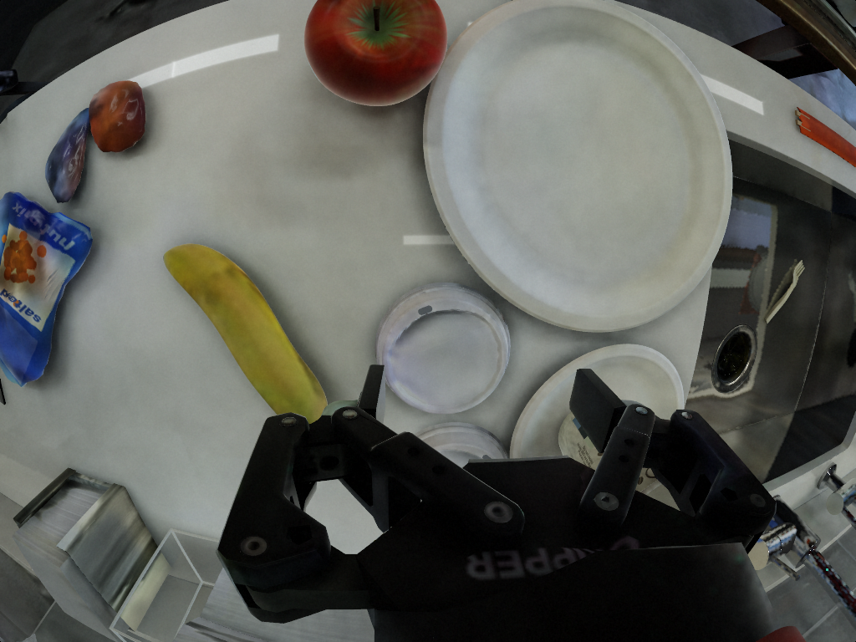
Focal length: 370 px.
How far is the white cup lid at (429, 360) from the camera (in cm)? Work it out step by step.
Actual size ~ 8.3 cm
Endpoints: (396, 394), (490, 300)
Size in pixels = sqrt((490 - 396)**2 + (394 - 300)**2) = 133 px
Distance from the camera = focal length * actual size / size in pixels = 370 * 8.3 / 133 = 23.1 cm
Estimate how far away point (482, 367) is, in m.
0.225
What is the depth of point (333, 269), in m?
0.223
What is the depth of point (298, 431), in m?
0.099
